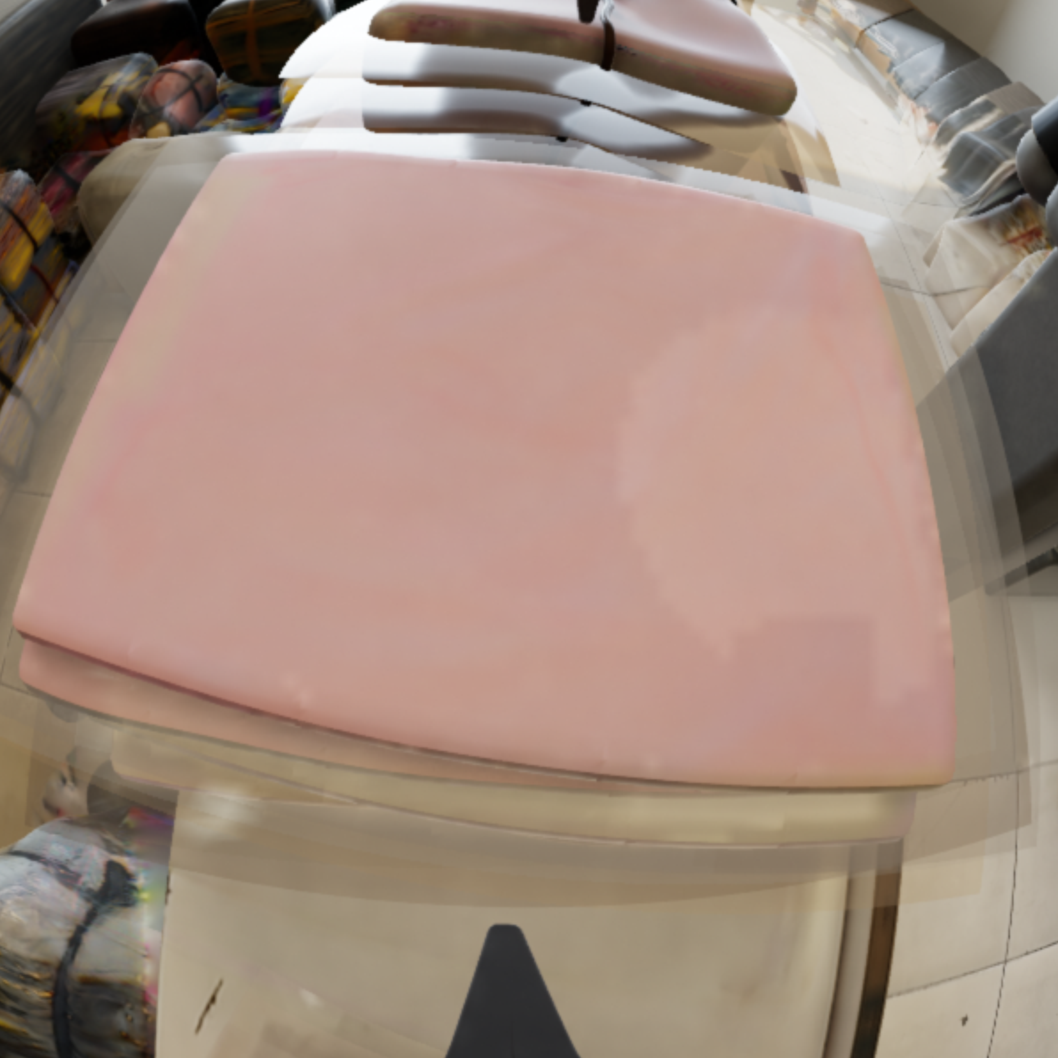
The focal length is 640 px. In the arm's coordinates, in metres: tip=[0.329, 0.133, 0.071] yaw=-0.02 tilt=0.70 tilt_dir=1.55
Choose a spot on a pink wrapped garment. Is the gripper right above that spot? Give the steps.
Pink wrapped garment: pixel (689, 528)
Spot straight below the gripper: (495, 870)
Error right in the image ≈ 0.056 m
Error up in the image ≈ 0.097 m
Image right, in the arm's axes = (cos(yaw), sin(yaw)) = (cos(-0.02), sin(-0.02)) = (1.000, -0.020)
Image up, in the arm's axes = (-sin(yaw), cos(yaw)) = (0.020, 1.000)
Move = error right * image right + error up * image up = 0.056 * (1.000, -0.020) + 0.097 * (0.020, 1.000) = (0.058, 0.096) m
Target = tip + move = (0.329, 0.133) + (0.058, 0.096) = (0.387, 0.229) m
Distance to move = sqrt(0.058^2 + 0.096^2) = 0.112 m
Lined up (within 0.02 m)? 0.112 >= 0.02, so no
